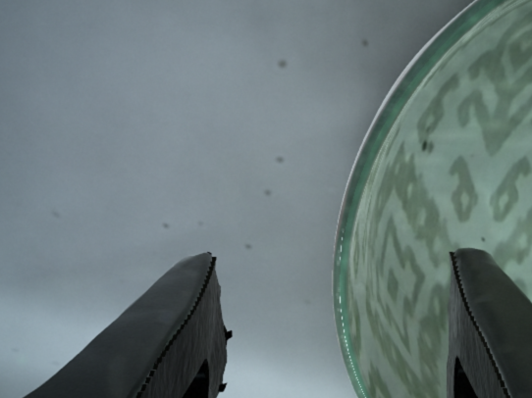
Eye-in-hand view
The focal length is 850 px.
Please check if the fingers are aligned to pixel (169, 133) within 2 centimetres. True or false?
Answer:
false
What advance is still needed to bring the fingertips level with pixel (169, 133)? Use cm. Tell me briefly.
Answer:
Estimated 7.8 centimetres.
